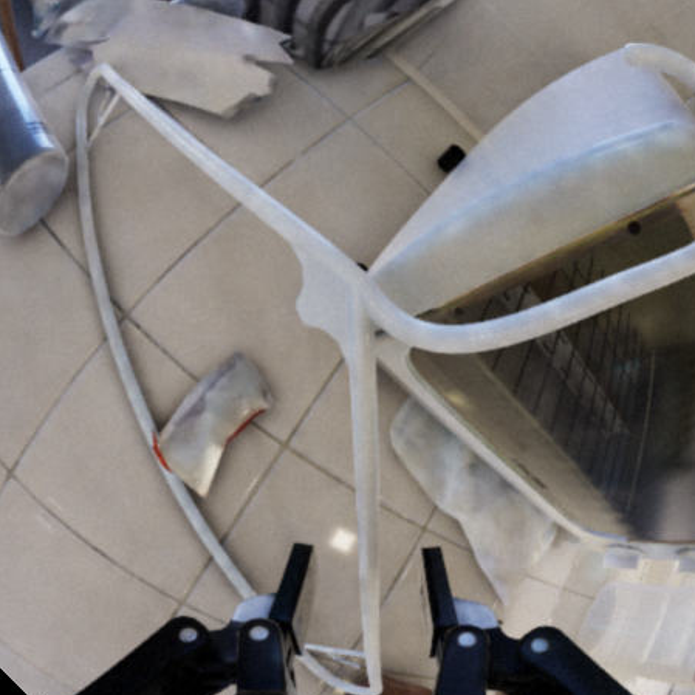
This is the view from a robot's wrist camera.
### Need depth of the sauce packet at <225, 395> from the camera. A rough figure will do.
around 0.18 metres

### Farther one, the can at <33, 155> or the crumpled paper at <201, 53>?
the crumpled paper

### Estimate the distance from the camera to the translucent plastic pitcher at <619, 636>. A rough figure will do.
around 0.23 metres

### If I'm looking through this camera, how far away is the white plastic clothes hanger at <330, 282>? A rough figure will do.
around 0.09 metres

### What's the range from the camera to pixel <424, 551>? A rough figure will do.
around 0.11 metres

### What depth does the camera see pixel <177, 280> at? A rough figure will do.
around 0.18 metres

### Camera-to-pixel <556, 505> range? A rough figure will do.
around 0.22 metres

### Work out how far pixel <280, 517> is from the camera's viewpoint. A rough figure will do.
around 0.18 metres

